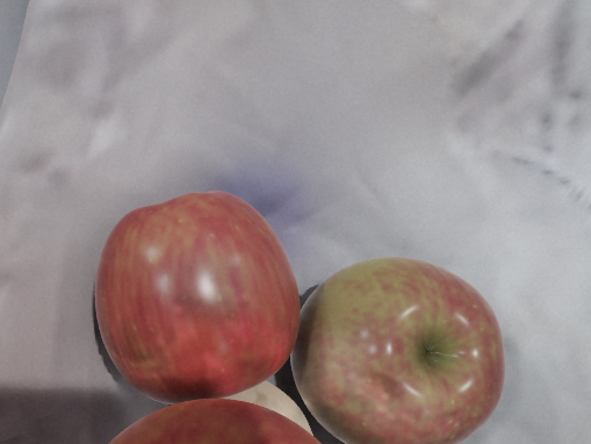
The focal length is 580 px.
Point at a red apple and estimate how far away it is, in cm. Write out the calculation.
Position in the image: (200, 294)
Opposite edges: (98, 326), (292, 270)
Apparent size = sqrt((292 - 98)^2 + (326 - 270)^2) = 202 px
Real size: about 7.0 cm
Distance from the camera = focal length * real size / apparent size = 580 * 7.0 / 202 = 20.1 cm
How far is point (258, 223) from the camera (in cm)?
20.5
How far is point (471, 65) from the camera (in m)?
0.22
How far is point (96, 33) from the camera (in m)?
0.19
